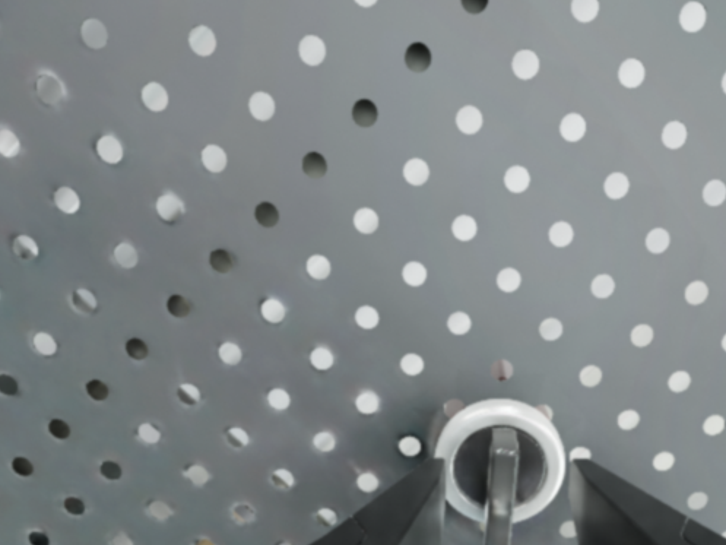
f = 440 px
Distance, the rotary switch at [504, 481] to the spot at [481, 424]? 1.6 cm
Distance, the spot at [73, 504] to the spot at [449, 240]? 48.6 cm
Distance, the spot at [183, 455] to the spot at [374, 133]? 9.5 cm
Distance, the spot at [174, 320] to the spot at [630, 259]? 11.1 cm
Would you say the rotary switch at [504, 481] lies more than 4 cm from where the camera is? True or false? True
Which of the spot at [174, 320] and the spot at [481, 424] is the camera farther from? The spot at [174, 320]
